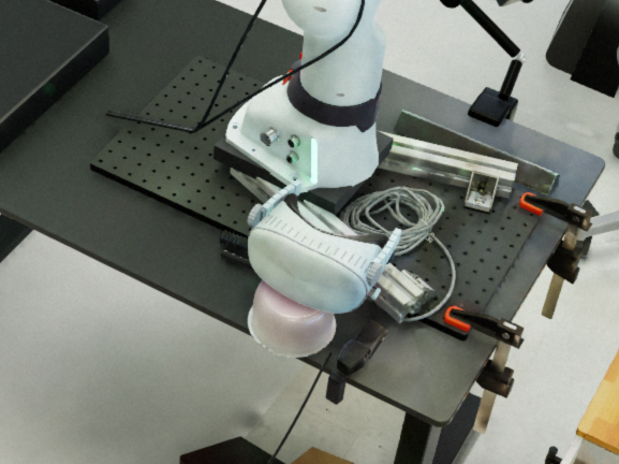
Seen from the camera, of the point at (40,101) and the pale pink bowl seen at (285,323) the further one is the point at (40,101).
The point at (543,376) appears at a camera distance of 2.73 m.
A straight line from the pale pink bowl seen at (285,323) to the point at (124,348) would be 0.98 m long.
